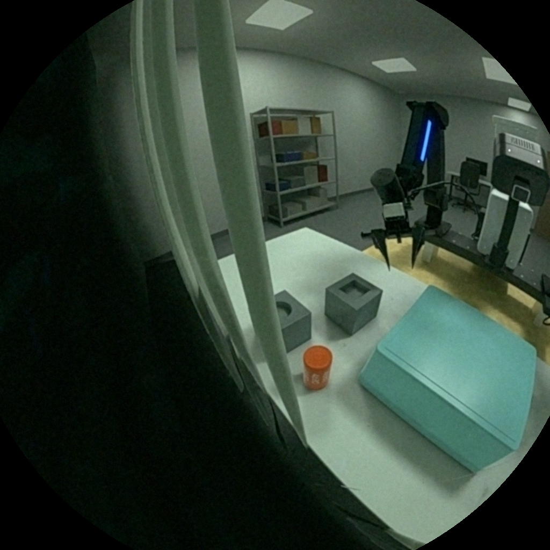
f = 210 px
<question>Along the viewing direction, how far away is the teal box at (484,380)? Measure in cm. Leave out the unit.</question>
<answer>17.4</answer>
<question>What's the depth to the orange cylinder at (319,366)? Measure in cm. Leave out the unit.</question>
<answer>29.3</answer>
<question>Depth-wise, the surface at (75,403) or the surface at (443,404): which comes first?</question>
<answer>surface at (443,404)</answer>
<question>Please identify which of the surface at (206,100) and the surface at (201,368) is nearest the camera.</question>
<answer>surface at (206,100)</answer>
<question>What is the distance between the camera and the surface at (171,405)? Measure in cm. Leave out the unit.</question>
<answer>95.6</answer>
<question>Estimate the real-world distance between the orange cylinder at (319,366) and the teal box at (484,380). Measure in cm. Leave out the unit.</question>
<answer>27.0</answer>
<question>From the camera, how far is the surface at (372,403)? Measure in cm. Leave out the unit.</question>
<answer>29.1</answer>
